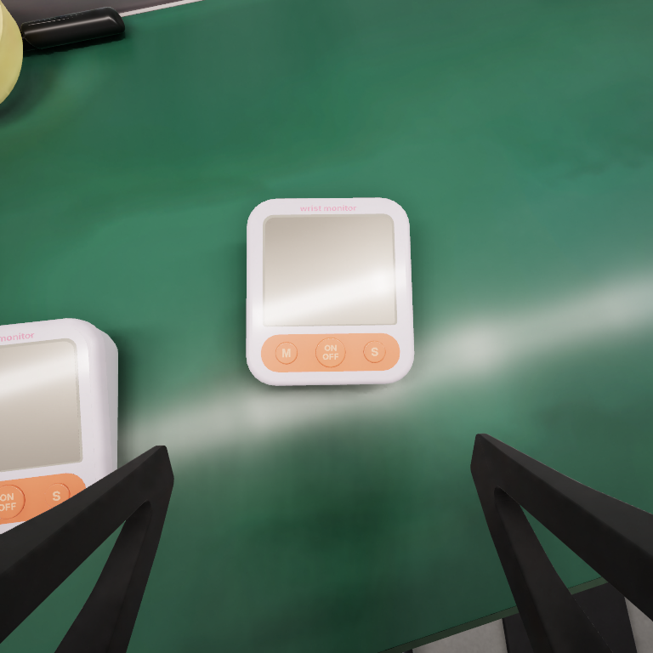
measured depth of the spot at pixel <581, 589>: 15.5 cm
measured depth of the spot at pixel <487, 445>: 10.2 cm
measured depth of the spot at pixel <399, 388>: 17.3 cm
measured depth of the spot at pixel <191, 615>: 15.2 cm
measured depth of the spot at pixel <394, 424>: 17.0 cm
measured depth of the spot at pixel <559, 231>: 19.3 cm
